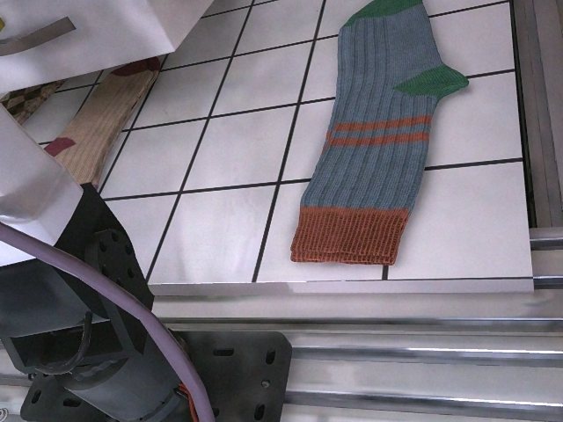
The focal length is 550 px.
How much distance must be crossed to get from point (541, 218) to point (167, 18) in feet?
1.26

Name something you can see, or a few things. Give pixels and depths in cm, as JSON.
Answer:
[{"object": "beige sock", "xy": [156, 66], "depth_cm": 66.7}, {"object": "blue sock", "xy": [372, 131], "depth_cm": 45.7}]

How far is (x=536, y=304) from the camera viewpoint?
13.87 inches

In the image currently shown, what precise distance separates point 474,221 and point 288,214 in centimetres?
14.3

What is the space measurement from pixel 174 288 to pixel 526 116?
34.0 cm

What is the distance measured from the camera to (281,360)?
0.35 m

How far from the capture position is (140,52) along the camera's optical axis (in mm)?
561

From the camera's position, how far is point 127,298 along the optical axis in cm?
25.0

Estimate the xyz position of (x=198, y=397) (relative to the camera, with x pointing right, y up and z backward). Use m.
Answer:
(-0.039, -0.087, -0.259)

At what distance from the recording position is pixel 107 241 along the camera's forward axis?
0.30 m

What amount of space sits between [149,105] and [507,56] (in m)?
0.38

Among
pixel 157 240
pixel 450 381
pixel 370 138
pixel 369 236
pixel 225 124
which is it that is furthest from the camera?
pixel 225 124

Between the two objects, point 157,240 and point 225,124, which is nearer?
point 157,240

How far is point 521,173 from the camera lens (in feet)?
1.29

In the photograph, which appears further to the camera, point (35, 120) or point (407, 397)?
point (35, 120)

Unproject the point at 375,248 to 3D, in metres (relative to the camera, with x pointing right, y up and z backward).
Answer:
(0.065, -0.026, -0.384)

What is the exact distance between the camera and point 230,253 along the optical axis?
0.44 meters

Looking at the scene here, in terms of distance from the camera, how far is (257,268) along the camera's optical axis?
1.394 ft
